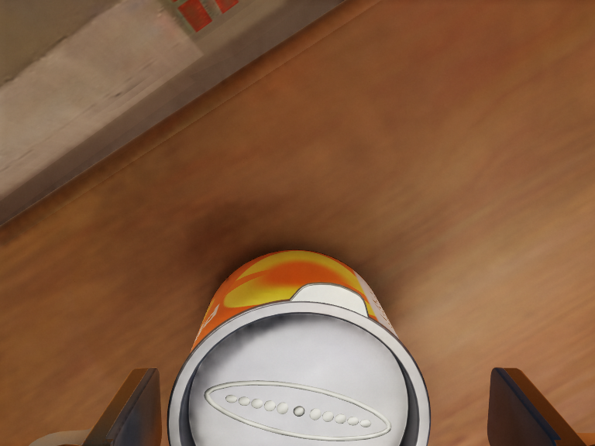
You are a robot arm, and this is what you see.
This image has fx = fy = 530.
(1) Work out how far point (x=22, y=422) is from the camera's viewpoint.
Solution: Approximately 7.5 in.
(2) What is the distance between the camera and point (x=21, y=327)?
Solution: Approximately 7.2 in.
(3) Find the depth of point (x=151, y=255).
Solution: Approximately 7.1 in.
